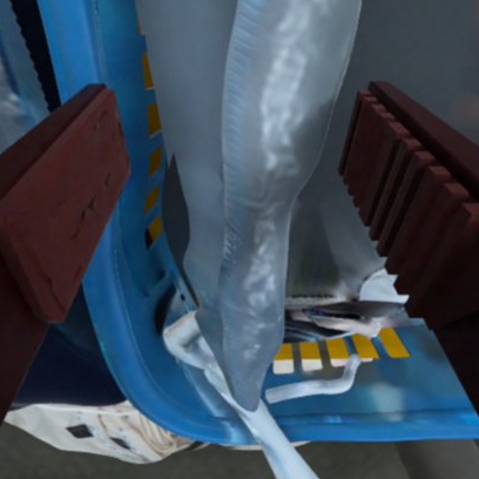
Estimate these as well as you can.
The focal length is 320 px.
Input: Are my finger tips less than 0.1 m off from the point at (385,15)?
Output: yes
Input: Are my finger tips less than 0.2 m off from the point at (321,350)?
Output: yes
